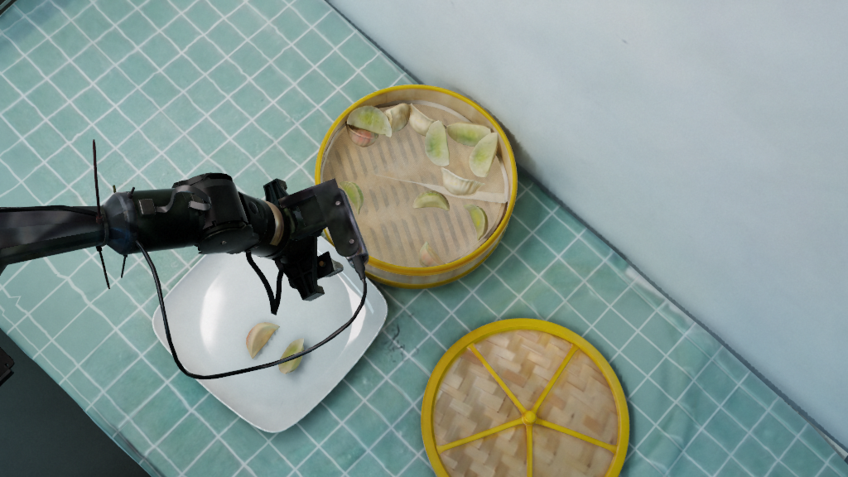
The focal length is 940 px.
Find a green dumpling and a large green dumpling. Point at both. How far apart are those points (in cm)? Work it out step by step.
Green dumpling: pixel (435, 149), depth: about 123.4 cm
Large green dumpling: pixel (378, 121), depth: about 122.8 cm
Difference across the image: about 8.2 cm
Depth difference = 123.4 - 122.8 = 0.6 cm
Straight-line distance = sqrt(difference across the image^2 + depth difference^2) = sqrt(8.2^2 + 0.6^2) = 8.2 cm
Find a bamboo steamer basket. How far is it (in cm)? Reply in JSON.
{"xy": [385, 95], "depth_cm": 123.9}
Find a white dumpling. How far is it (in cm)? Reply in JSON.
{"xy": [463, 189], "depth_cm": 121.6}
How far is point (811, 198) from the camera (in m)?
0.876
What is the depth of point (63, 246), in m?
0.817
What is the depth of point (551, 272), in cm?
123.8
